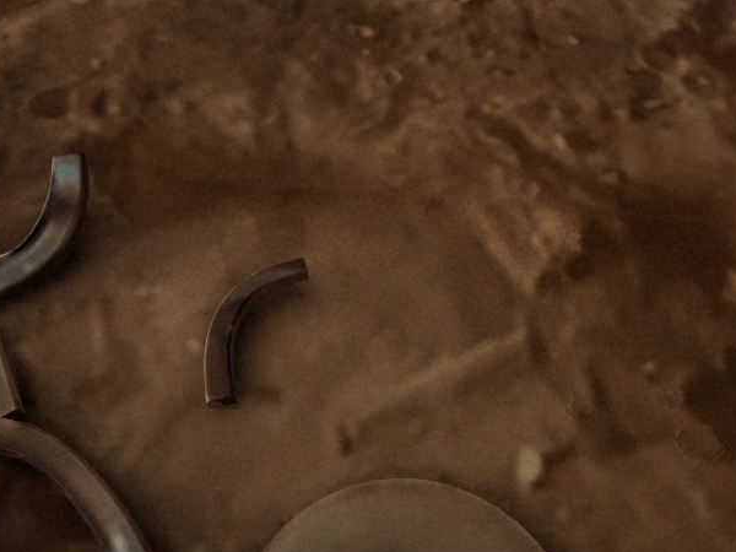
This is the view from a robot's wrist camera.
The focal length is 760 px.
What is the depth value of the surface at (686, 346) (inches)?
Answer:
Approx. 11.0 inches
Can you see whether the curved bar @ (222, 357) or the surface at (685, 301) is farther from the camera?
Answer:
The surface at (685, 301)
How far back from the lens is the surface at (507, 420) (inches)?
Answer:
Approx. 9.9 inches
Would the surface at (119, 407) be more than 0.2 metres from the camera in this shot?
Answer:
Yes
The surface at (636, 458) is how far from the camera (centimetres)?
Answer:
Approx. 24.4 centimetres
